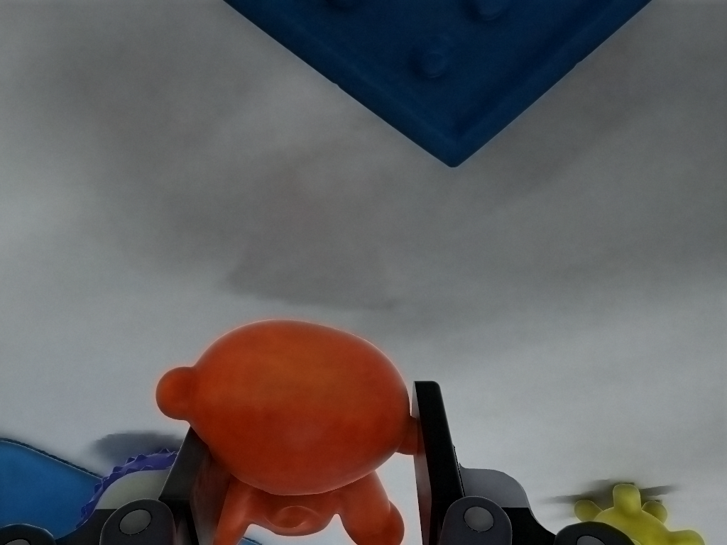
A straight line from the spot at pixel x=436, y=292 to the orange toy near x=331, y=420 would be 10.8 cm long.
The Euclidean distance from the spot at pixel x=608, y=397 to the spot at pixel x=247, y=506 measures 19.0 cm.
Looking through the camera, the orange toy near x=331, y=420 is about 10.7 cm away.
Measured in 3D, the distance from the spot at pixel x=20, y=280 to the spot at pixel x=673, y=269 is 25.4 cm.
